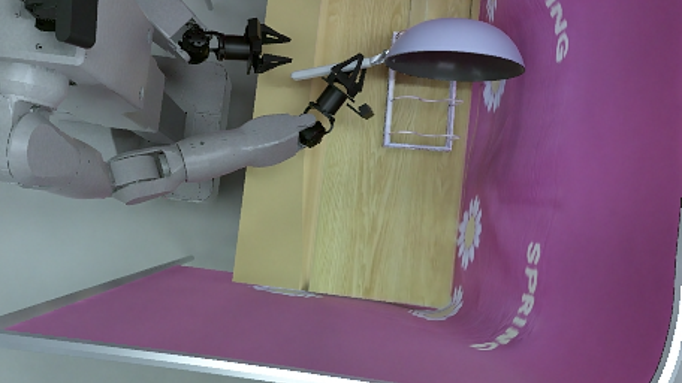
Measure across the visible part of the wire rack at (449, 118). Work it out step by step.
Real size ≈ 19.0 cm
Opposite edges: (386, 108), (454, 114)
Apparent size = √((454 − 386)² + (114 − 108)²) = 68 px
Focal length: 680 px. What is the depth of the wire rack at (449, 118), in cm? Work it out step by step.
Depth = focal length × real size ÷ apparent size = 680 × 19.0 ÷ 68 = 190.0 cm
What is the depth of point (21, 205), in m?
2.612
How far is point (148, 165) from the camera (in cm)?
149.0
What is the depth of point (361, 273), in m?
1.876
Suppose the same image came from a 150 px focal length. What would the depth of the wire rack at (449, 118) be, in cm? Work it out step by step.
Depth = focal length × real size ÷ apparent size = 150 × 19.0 ÷ 68 = 41.9 cm
